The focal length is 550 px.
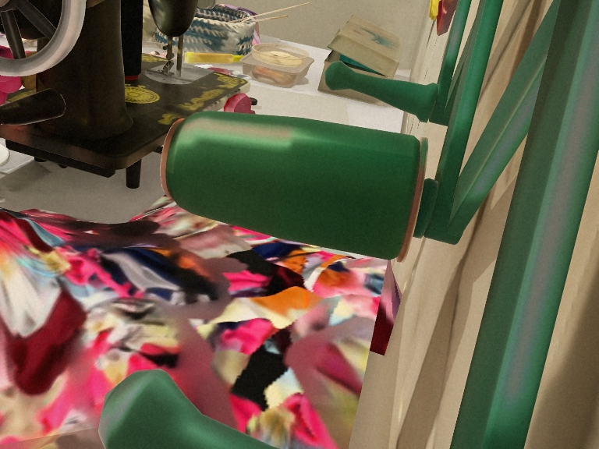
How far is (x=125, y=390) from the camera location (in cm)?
11.9

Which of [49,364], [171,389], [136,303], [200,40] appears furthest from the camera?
[200,40]

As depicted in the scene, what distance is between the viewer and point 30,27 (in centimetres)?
44.9

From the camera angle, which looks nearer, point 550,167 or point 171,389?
point 550,167

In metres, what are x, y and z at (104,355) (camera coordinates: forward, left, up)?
(0.347, 0.123, -0.082)

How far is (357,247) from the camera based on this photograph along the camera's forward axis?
240 millimetres

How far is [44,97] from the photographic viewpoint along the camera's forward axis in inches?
18.95

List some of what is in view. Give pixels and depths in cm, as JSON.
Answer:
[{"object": "green peg rack", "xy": [551, 164], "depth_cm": 10.2}, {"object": "yellow glue stick", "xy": [227, 59], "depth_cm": 114.2}, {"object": "translucent food container", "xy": [266, 73], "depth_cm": 107.3}, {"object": "round translucent container", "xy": [284, 56], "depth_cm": 113.7}, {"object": "green cylinder", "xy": [249, 178], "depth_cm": 23.2}]

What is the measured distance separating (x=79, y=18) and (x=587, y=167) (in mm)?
416

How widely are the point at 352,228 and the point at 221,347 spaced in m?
0.15

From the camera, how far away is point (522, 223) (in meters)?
0.11

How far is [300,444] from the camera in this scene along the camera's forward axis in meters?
0.29

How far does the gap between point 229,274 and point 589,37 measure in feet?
1.12

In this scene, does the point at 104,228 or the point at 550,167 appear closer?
the point at 550,167

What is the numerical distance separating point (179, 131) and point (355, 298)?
18.9cm

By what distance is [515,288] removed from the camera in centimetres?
10.5

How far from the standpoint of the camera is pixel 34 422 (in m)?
0.31

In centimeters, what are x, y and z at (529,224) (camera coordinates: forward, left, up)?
(10.6, -4.4, 0.0)
